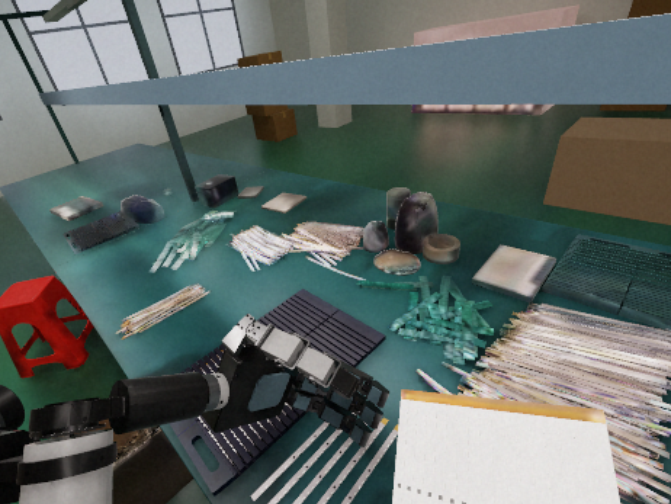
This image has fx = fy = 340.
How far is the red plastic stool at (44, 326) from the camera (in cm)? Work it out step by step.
True size ≈ 51.8 cm
Endpoints: (23, 281), (62, 364)
Size in pixels = √((62 − 23)² + (364 − 281)²) = 92 px
Depth = focal length × true size ÷ size in pixels = 340 × 51.8 ÷ 92 = 191.4 cm
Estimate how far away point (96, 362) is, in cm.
194.4
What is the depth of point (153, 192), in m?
1.96
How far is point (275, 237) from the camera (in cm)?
125.5
